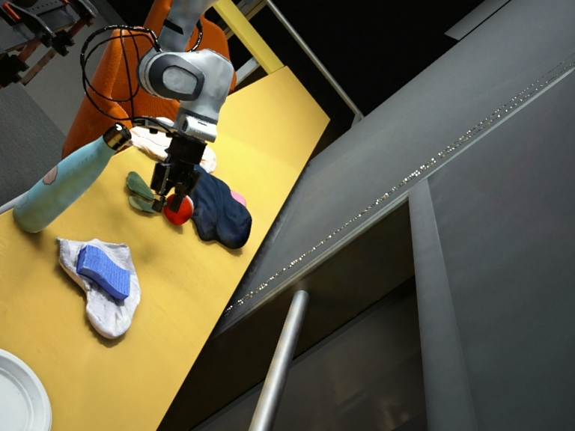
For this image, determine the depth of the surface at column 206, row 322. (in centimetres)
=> Approximately 149 centimeters
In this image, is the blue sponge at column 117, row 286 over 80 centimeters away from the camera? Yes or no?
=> Yes
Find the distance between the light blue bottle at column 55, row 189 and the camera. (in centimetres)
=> Approximately 114 centimeters
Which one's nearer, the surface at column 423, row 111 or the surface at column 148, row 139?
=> The surface at column 148, row 139
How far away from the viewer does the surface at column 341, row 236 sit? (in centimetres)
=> Approximately 161 centimeters
